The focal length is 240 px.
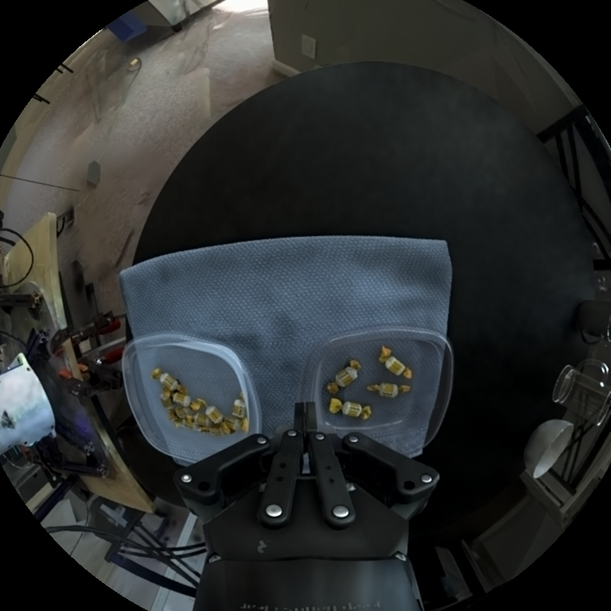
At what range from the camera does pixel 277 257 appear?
25.8 cm

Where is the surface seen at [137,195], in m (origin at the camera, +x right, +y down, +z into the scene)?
(-0.887, -0.581, 0.933)

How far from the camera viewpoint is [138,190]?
0.929 m

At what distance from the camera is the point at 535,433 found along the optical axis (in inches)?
11.99

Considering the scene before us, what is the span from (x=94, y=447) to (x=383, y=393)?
55.3cm

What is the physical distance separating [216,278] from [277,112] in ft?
0.768

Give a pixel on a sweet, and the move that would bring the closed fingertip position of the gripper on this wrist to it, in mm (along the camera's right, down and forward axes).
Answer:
(395,366), offset (108, -9, 94)

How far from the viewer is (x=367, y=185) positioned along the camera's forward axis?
25.6cm

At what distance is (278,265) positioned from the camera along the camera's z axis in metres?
0.260

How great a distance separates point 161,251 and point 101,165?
148.0 centimetres

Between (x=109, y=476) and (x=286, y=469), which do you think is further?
(x=109, y=476)

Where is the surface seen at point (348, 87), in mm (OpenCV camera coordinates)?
(62, -312, 232)

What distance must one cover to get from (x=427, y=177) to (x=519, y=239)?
0.652 feet

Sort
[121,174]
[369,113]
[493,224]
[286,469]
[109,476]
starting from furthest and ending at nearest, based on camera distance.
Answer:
[121,174] > [109,476] > [493,224] > [369,113] > [286,469]

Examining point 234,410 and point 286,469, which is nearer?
point 286,469

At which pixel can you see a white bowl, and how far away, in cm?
(536, 438), 28.9 cm

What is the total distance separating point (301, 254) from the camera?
0.848 ft

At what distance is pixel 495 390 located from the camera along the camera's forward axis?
301mm

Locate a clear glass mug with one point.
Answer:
(558,395)

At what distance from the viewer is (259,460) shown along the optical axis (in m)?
0.112
